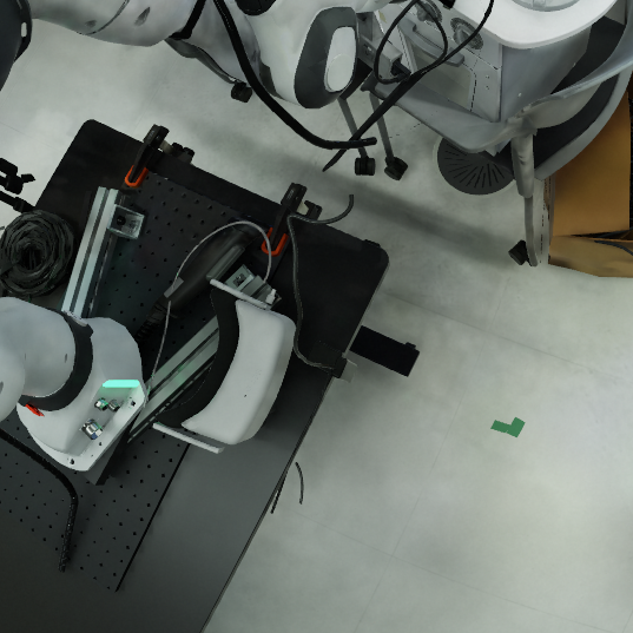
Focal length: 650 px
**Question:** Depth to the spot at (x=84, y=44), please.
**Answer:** ~2.05 meters

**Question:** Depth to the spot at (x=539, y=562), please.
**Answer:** ~1.45 meters

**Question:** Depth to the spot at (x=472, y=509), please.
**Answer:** ~1.51 meters

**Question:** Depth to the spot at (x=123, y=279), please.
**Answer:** ~0.98 meters

